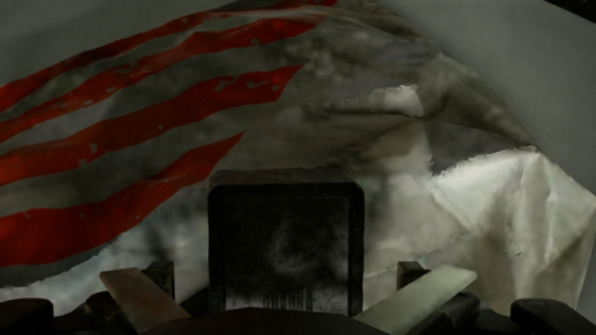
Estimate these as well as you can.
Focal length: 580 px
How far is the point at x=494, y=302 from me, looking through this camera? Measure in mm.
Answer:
209 mm.
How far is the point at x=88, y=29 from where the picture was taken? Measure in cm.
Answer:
43.7 cm.
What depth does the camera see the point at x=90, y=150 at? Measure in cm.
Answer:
23.8 cm.
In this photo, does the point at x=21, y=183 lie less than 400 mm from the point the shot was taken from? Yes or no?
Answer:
Yes.
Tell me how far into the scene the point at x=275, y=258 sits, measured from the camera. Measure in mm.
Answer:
179 mm.
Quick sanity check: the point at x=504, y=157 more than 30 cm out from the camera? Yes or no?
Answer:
No.
